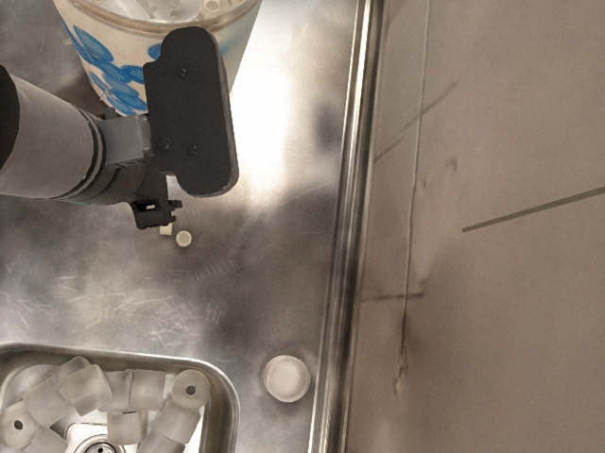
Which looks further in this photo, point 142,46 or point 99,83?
point 99,83

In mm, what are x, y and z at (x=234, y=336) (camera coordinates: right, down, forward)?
(-86, 141, 658)

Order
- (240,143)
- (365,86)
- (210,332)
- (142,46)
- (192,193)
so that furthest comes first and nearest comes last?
(365,86)
(240,143)
(210,332)
(142,46)
(192,193)

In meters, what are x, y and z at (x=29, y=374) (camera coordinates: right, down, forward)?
(-0.369, 0.200, 0.695)

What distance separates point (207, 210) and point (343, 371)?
271 millimetres

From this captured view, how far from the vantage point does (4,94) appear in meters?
0.186

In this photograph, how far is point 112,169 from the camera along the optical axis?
0.311 meters

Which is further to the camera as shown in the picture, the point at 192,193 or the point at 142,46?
the point at 142,46

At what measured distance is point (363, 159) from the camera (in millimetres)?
704

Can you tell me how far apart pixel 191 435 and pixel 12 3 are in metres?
0.614

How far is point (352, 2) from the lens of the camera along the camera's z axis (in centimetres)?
77.7

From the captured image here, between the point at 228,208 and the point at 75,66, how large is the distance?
0.269 meters

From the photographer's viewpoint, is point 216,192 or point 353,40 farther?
point 353,40

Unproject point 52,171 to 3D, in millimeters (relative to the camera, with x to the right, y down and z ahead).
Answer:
(-123, -27, 252)

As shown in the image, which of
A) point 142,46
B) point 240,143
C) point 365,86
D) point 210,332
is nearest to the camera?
point 142,46

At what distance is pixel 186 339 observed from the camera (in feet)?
2.111

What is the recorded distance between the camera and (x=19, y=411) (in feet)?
2.129

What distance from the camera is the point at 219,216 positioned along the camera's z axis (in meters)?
0.678

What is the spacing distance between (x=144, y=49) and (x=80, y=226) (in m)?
0.270

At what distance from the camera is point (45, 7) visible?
2.197 feet

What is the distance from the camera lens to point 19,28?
2.157 ft

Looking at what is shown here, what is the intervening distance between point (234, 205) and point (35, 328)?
0.281m

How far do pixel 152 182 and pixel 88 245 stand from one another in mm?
260
